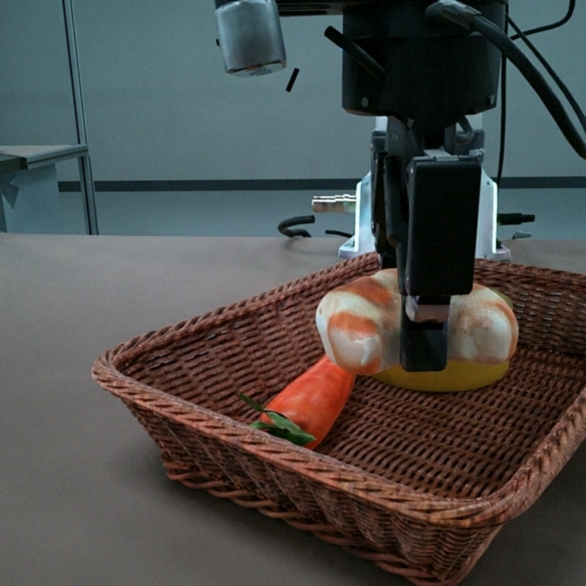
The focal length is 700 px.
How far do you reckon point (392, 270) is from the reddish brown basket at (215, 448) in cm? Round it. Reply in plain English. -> I get 13 centimeters.
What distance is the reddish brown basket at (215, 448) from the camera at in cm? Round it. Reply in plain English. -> Somewhere near 34 centimeters.
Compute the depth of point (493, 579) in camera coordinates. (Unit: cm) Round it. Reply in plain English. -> Estimated at 31 centimeters.
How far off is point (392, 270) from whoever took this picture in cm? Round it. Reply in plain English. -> Depth: 37 centimeters.
